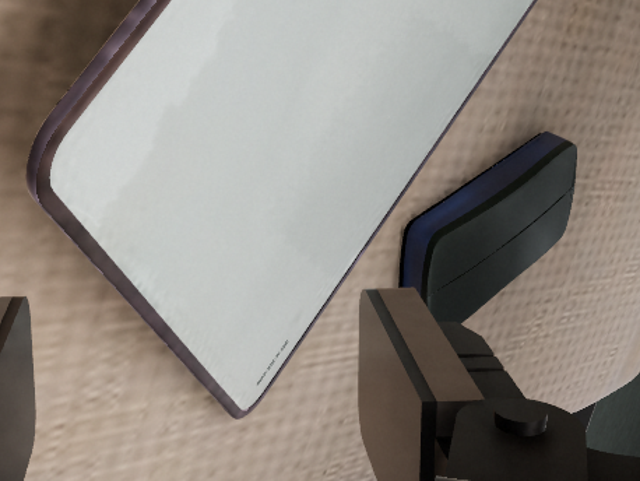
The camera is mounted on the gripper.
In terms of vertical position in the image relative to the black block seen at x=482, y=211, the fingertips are further down.
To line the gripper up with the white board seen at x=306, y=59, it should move 3 centimetres to the right and 2 centimetres up.
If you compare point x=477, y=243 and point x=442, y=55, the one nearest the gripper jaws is point x=442, y=55.
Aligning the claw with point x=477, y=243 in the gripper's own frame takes 12 centimetres to the right and 8 centimetres down.
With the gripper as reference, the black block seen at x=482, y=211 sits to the right.
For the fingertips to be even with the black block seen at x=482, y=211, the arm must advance 31 centimetres.
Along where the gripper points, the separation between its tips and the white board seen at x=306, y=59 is 17 centimetres.
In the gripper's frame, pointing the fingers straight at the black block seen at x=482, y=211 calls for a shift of 12 centimetres to the right and 7 centimetres down.
